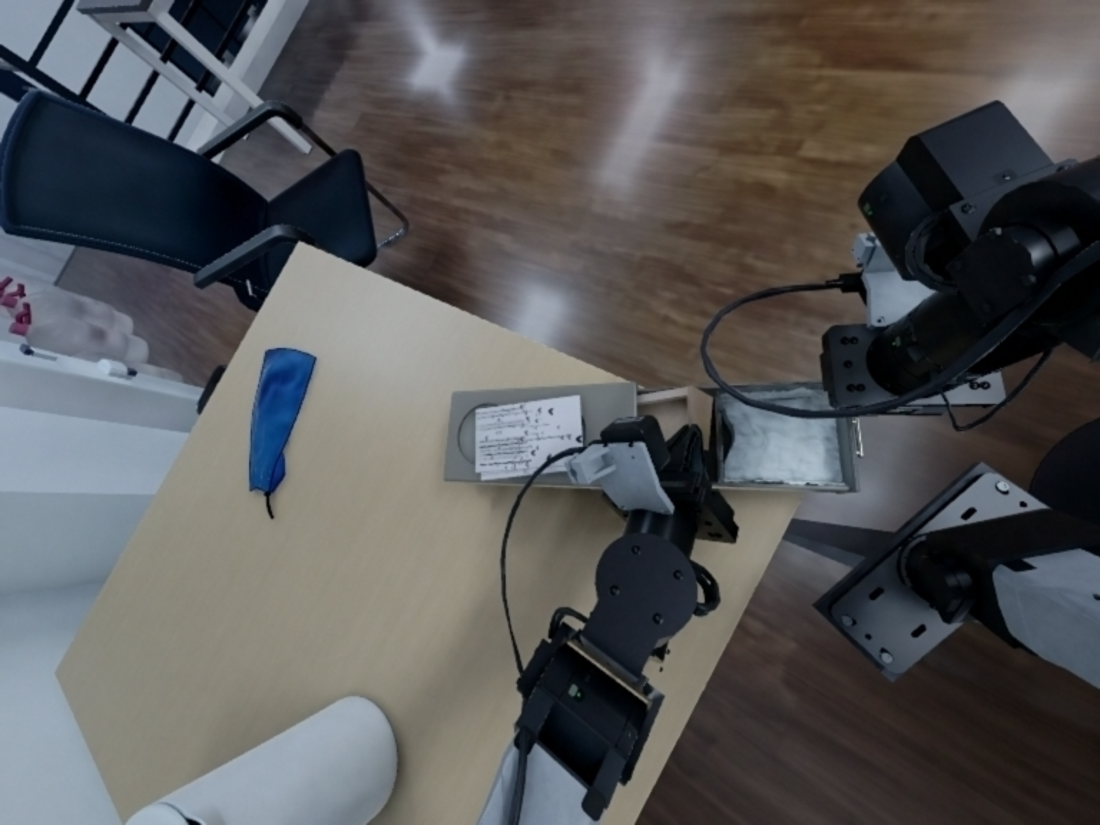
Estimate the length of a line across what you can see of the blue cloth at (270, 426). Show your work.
Actual size ≈ 26.6 cm
Edges: (254, 489), (292, 349)
Size in the image = √((292 − 254)² + (489 − 349)²) = 145 px
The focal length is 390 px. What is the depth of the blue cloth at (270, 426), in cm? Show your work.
Depth = focal length × actual size ÷ size in the image = 390 × 26.6 ÷ 145 = 71.5 cm
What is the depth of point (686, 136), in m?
1.420
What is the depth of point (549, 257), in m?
1.516
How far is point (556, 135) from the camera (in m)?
1.636
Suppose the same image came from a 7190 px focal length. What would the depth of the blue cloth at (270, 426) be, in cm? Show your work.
Depth = focal length × actual size ÷ size in the image = 7190 × 26.6 ÷ 145 = 1319.0 cm
